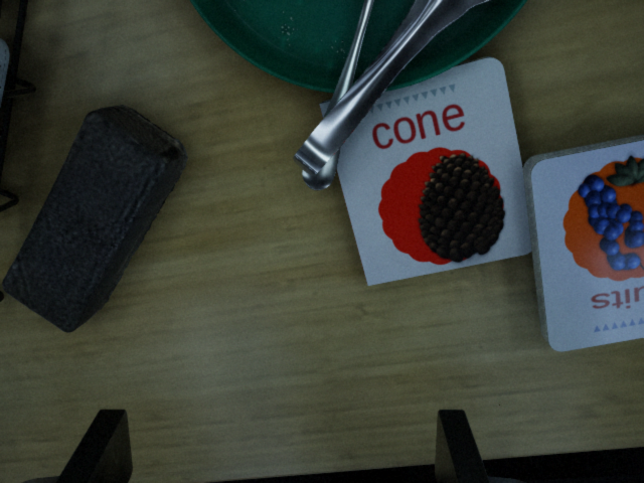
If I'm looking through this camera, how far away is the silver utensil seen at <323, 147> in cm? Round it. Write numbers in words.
Twenty-nine centimetres.
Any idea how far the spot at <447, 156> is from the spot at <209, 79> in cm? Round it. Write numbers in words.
Thirteen centimetres.
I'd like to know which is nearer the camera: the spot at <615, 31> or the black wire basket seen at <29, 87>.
The spot at <615, 31>.
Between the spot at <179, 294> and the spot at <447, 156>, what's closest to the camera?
The spot at <447, 156>.
